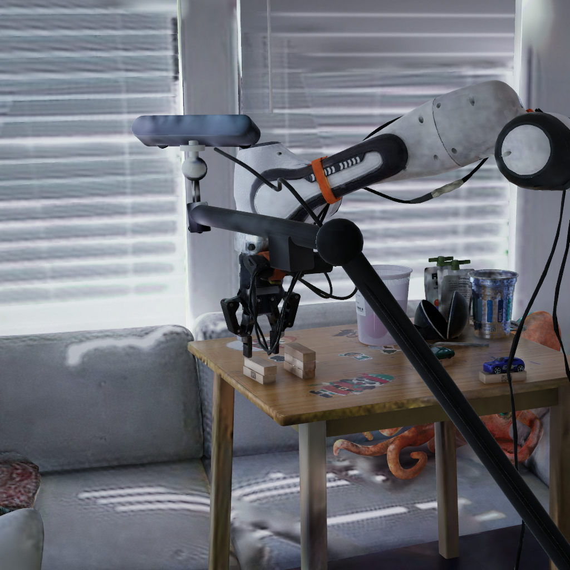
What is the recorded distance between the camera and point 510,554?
7.641 feet

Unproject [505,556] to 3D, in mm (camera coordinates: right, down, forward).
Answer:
(484, 595, 2321)

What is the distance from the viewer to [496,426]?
2815 millimetres

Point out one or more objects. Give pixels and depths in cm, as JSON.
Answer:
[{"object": "wooden block", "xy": [266, 369], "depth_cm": 176.5}, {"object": "orange octopus", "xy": [394, 445], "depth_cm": 273.7}]

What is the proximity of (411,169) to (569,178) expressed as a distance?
0.235 metres

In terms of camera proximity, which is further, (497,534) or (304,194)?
(497,534)

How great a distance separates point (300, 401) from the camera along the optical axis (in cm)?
167.3

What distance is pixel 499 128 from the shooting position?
1499 millimetres

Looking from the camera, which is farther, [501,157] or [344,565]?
[344,565]

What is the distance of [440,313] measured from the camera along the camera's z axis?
2.182 metres

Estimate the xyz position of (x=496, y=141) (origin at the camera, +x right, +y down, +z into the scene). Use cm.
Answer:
(28.9, -19.5, 144.2)

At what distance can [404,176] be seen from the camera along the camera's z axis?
1.559 m

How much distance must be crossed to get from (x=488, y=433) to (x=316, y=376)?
2.478 feet

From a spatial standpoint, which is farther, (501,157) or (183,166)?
(501,157)

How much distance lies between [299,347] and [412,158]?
0.441 meters

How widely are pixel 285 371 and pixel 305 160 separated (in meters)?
0.380

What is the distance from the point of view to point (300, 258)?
1.126 m

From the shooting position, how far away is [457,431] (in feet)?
9.248
